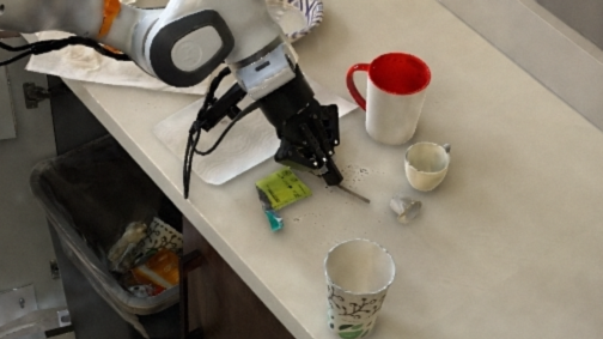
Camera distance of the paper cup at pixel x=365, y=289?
5.1 feet

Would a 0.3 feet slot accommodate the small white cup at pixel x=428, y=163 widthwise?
yes

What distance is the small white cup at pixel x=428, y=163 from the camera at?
5.6 feet

